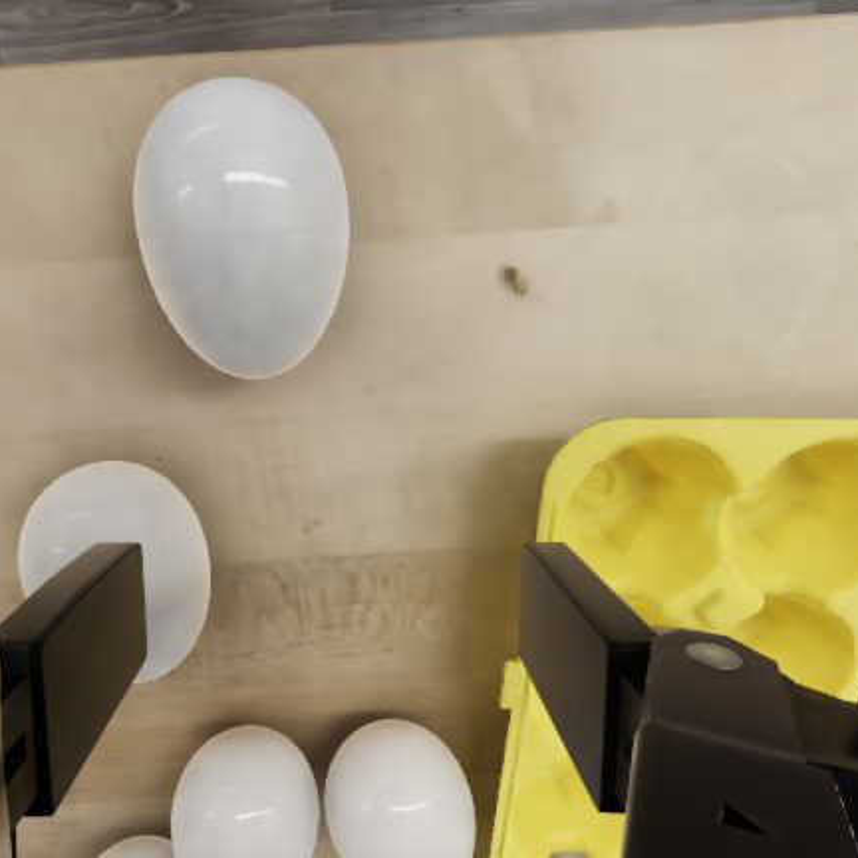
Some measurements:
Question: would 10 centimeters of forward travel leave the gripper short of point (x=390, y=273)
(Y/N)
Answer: N

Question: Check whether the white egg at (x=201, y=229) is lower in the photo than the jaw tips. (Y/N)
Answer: N.

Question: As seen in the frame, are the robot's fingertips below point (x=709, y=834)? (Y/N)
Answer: N.

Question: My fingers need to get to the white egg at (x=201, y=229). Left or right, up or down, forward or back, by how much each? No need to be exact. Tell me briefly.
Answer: Looks like 2 centimeters left, 6 centimeters up and 1 centimeter forward.

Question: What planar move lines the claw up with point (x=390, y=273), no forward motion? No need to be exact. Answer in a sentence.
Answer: That's 1 centimeter right and 6 centimeters up.

